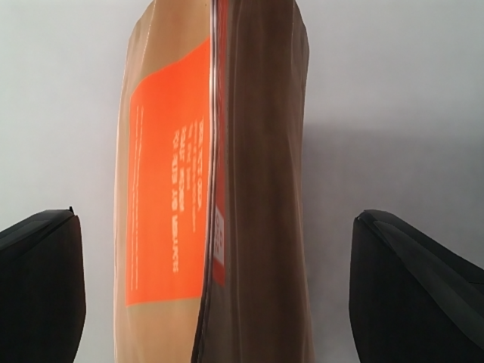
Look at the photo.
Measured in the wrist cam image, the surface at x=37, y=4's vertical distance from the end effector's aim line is 2.6 centimetres up.
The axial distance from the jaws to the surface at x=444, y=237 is 13.9 centimetres.
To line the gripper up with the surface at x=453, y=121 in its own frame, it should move 10.6 centimetres right and 2.5 centimetres down.
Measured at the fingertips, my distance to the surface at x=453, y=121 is 20.6 centimetres.
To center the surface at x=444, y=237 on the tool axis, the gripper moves 9.6 centimetres right and 6.9 centimetres down.
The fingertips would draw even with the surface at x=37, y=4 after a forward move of 21.6 centimetres.
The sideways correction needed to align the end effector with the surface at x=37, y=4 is 10.1 centimetres left.
